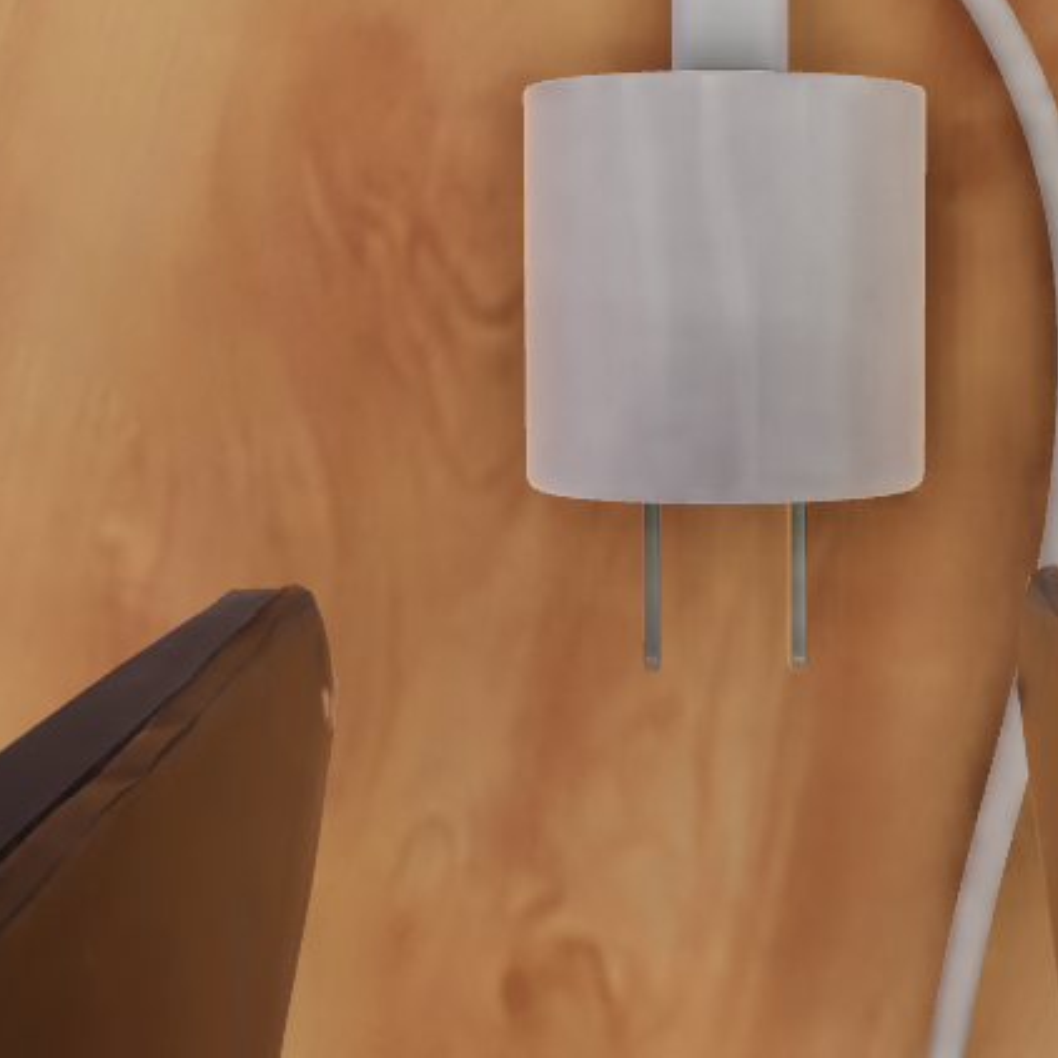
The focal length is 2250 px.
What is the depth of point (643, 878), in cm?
21.7
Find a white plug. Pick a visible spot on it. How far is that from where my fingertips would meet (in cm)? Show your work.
Where the fingertips would meet: pixel (666, 554), depth ≈ 14.2 cm
White plug: pixel (745, 284), depth ≈ 17.9 cm
Ahead = object depth - fingertip depth = 17.9 - 14.2 = 3.7 cm
Right of the fingertips ≈ 0.4 cm
Down from the fingertips ≈ -1.8 cm
Straight-line distance = √(ahead² + right² + down²) = √(3.7² + 0.4² + (-1.8)²) = 4.1 cm
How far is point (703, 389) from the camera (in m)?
0.179
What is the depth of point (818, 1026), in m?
0.213
